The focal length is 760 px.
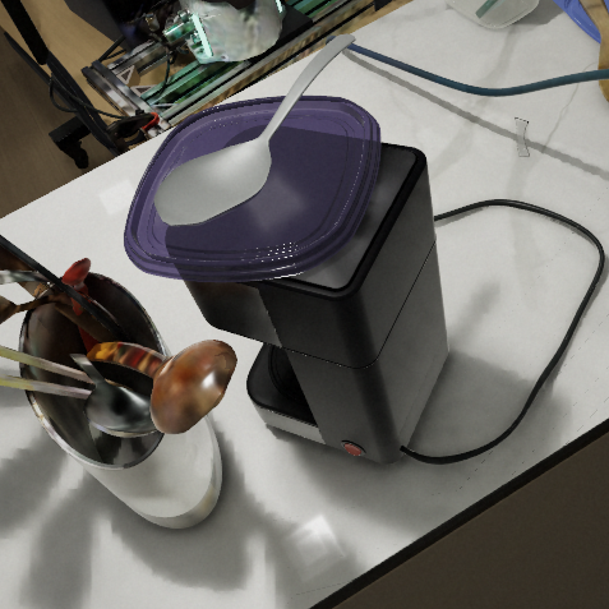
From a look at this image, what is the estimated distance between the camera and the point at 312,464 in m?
0.679

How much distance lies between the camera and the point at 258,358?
0.702 m

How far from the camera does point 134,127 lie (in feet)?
4.115

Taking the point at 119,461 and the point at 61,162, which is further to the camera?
the point at 61,162

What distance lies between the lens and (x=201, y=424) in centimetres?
64.9

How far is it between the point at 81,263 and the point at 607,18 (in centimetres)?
69.7

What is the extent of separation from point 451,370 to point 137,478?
0.989ft

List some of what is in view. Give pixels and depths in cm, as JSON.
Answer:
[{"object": "metal ladle", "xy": [107, 418], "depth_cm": 57.5}, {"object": "black slotted spoon", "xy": [40, 268], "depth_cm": 65.5}, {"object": "metal spoon", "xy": [185, 193], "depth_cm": 52.6}, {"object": "black power cord", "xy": [544, 212], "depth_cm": 77.9}, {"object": "varnished wooden ladle", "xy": [206, 383], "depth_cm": 46.9}]

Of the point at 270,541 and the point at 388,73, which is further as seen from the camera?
the point at 388,73

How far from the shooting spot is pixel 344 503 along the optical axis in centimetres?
65.1

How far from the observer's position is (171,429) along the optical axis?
476 mm

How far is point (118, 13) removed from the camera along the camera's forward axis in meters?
1.351

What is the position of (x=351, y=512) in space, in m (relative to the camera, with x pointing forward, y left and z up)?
(0.645, -0.040, -0.177)

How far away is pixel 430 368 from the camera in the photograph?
66.3cm

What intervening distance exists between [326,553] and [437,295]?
9.17 inches

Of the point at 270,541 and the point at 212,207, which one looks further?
the point at 270,541

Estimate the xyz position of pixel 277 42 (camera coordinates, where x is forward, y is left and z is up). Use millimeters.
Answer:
(1320, 46, 454)

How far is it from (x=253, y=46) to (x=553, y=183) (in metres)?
0.676
